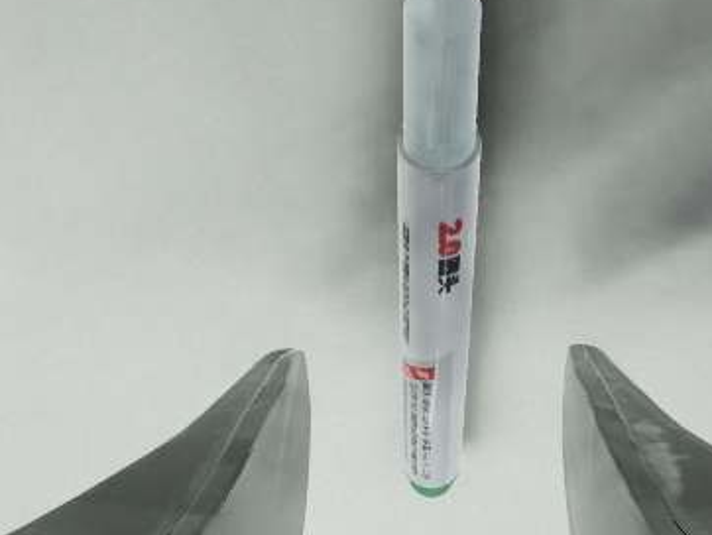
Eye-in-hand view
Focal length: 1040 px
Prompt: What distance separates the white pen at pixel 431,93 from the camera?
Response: About 0.11 m from the camera.

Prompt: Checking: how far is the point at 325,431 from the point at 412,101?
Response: Just about 0.10 m.

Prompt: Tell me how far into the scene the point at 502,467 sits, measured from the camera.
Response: 0.22 m from the camera.

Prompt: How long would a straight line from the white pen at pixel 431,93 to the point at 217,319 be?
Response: It comes to 0.07 m.

